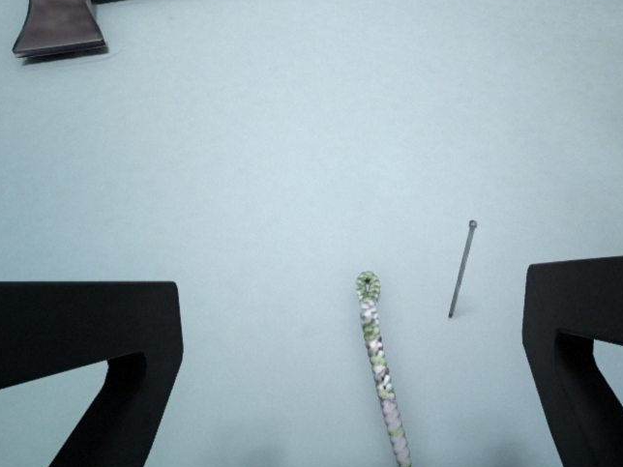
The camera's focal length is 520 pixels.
Input: Is the separation between pixel (10, 419) and the camera under 10 cm? Write 1 for yes and 0 for no.
Output: 0
Input: Is it pixel (260, 145) or the steel pin seen at (468, 244) that's closer to the camera?
Output: the steel pin seen at (468, 244)
Input: the depth at pixel (450, 373)?
Output: I'd say 15.3 cm.
Input: How far into the scene is pixel (403, 203), counting from the camera?
Output: 19.8 cm or so.
